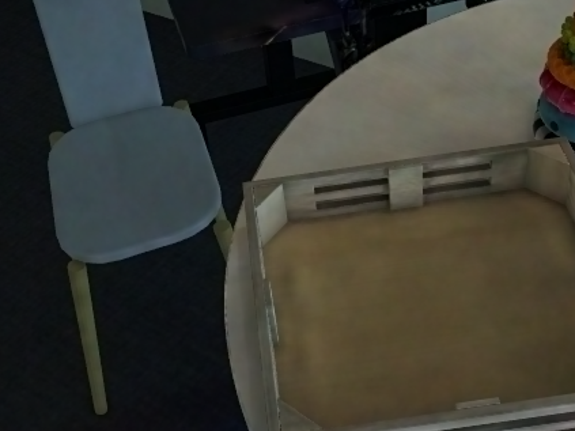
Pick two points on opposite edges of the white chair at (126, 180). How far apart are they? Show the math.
Actual span: about 32.7 cm
Opposite edges: (51, 197), (212, 162)
Span in pixels = sqrt((212 - 51)^2 + (197 - 162)^2) = 165 px
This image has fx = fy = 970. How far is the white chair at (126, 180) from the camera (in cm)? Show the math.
Depth = focal length * actual span / span in pixels = 970 * 32.7 / 165 = 192.2 cm
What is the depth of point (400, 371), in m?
0.769
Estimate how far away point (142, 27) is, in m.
2.027
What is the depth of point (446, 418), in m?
0.675
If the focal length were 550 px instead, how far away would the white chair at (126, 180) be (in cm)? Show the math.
Depth = focal length * actual span / span in pixels = 550 * 32.7 / 165 = 109.0 cm
